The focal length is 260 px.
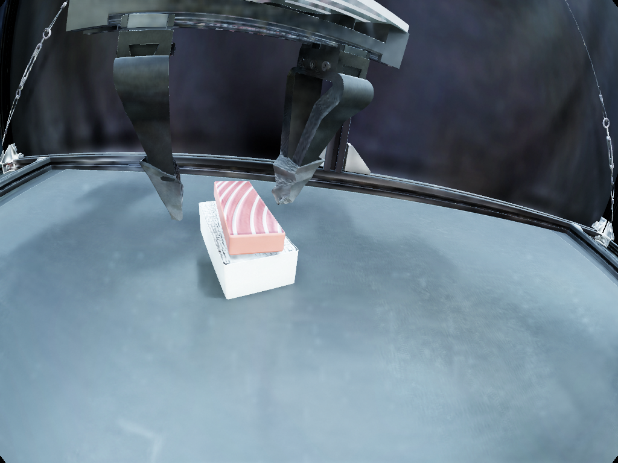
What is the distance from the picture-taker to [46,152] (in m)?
0.267

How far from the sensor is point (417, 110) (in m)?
0.254

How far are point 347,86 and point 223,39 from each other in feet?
0.699

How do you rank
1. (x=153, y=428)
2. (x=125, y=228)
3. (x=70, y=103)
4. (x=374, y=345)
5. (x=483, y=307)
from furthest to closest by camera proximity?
1. (x=70, y=103)
2. (x=125, y=228)
3. (x=483, y=307)
4. (x=374, y=345)
5. (x=153, y=428)

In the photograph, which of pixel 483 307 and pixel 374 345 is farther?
pixel 483 307

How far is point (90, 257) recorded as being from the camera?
0.123 m

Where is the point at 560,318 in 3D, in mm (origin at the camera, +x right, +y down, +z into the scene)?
(184, 63, 122)

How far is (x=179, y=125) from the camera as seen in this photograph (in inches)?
10.37

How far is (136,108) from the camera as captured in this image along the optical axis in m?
0.068

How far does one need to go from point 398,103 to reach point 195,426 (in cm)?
30.7

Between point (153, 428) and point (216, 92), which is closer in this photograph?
point (153, 428)

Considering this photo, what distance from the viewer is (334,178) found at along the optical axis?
0.921ft

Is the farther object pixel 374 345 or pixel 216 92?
pixel 216 92

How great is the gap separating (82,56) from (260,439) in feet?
1.450

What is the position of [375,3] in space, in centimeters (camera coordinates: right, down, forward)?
(2.8, -9.7, 8.0)

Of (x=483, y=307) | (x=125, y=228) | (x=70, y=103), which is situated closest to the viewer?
(x=483, y=307)

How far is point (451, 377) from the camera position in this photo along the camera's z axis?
9.0cm

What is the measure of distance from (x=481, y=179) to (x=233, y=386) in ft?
1.149

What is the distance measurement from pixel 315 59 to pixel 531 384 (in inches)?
7.69

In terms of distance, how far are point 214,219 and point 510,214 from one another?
37.1cm

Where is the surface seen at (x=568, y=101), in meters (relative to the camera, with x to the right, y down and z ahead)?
(0.386, -0.193, 0.218)

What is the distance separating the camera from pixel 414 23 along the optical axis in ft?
0.673

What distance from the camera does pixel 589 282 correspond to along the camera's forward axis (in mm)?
168
